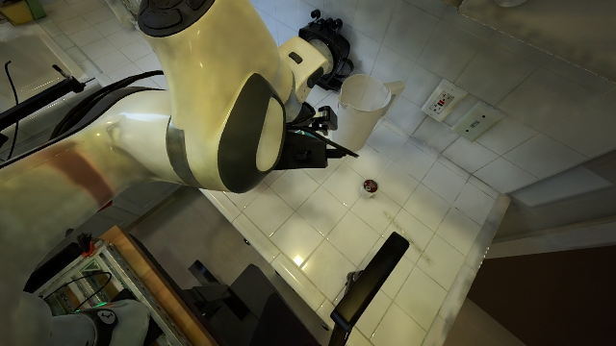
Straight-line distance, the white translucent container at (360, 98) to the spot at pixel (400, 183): 0.291 metres.
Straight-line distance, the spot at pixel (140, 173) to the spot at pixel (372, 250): 0.544 metres.
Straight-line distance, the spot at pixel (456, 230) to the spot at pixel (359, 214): 0.280 metres.
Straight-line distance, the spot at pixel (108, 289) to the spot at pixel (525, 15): 0.995 metres.
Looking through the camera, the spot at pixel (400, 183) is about 0.673 metres away.
